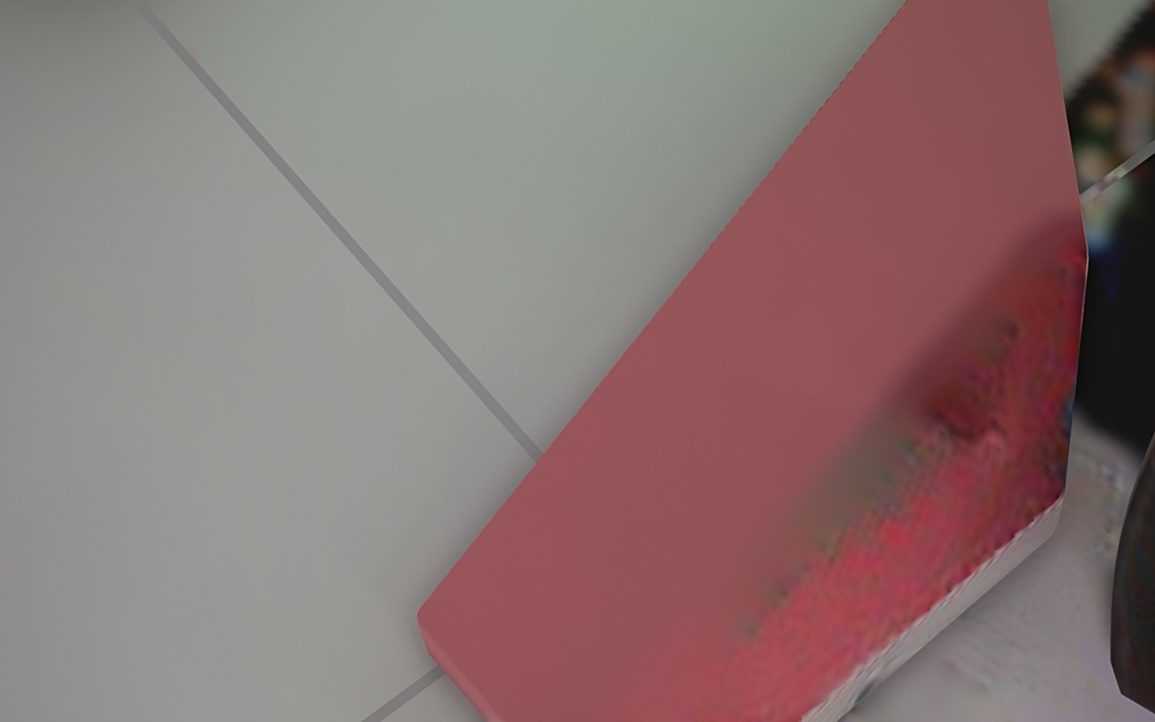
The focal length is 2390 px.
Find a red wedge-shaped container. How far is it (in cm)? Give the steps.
Location: (759, 458)
Edges: (676, 288), (1019, 563)
Size in the image = √((1019 − 676)² + (563 − 288)²) = 440 px
Actual size ≈ 12.7 cm
Distance from the camera = focal length × actual size / size in the image = 2390 × 12.7 / 440 = 69.0 cm
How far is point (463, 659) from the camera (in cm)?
64.8
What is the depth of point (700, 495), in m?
0.667
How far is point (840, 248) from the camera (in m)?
0.703
